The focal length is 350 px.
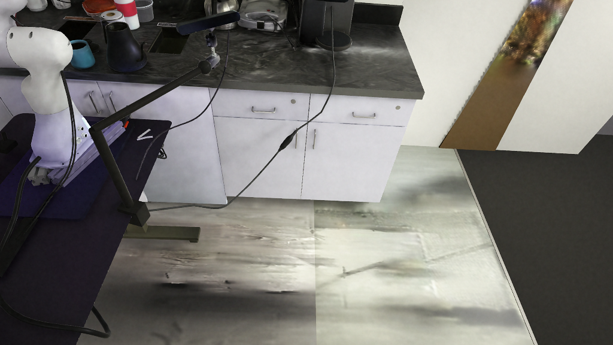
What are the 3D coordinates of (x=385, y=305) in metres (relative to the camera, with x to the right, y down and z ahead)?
(0.383, 0.646, 1.713)

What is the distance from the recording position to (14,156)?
4.027 feet

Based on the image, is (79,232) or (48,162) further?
(48,162)

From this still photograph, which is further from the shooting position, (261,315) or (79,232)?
(261,315)

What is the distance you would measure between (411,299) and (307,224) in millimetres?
666

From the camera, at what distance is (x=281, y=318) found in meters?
1.635

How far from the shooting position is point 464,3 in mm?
1797

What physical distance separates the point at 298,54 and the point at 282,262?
3.394 ft

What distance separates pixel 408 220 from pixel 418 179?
354 millimetres

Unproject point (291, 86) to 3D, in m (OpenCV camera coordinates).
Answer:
(-0.062, -0.349, 1.429)

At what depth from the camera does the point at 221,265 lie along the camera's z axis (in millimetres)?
1796

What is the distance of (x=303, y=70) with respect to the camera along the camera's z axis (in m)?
1.499

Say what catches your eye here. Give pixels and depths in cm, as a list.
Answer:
- drawer (300, 111): 154.1 cm
- kettle (121, 43): 133.1 cm

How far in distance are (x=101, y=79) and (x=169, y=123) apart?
32.7 cm

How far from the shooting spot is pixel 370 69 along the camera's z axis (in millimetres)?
1543

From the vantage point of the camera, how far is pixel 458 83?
214.3 centimetres

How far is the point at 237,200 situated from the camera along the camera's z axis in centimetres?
208.1

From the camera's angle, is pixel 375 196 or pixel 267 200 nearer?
pixel 375 196
